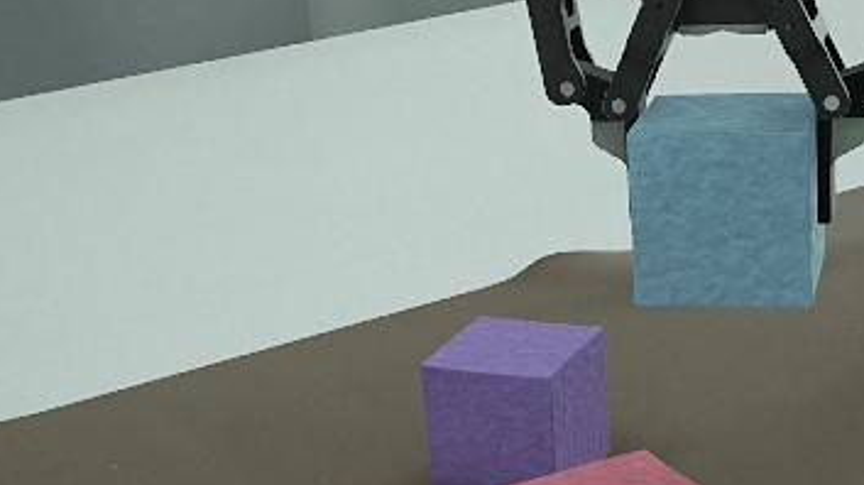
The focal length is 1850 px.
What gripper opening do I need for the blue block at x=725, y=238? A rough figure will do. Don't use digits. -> six centimetres
